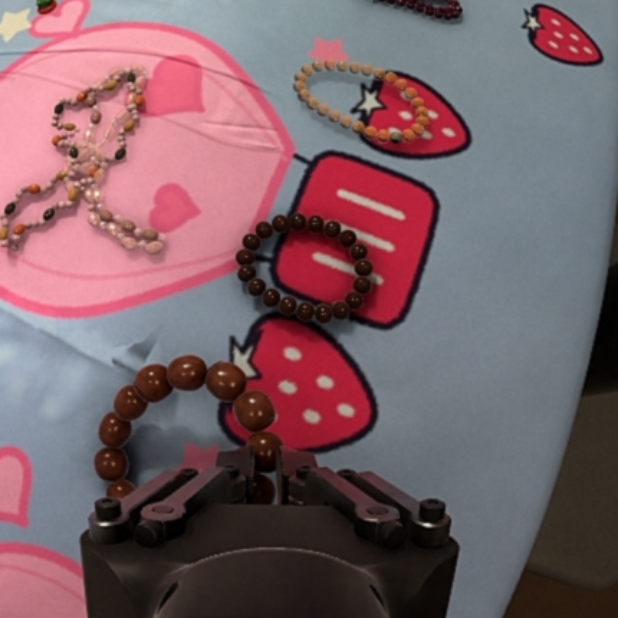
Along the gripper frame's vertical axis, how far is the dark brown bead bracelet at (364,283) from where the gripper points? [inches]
up 2.9 inches
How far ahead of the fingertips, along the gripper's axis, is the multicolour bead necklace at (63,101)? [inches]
~3.6 inches
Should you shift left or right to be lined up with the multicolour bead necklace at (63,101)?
left
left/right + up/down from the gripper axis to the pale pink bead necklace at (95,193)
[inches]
left 3.7 inches and up 4.9 inches
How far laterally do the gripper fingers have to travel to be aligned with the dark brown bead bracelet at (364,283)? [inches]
right 2.0 inches
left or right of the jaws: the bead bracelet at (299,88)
right
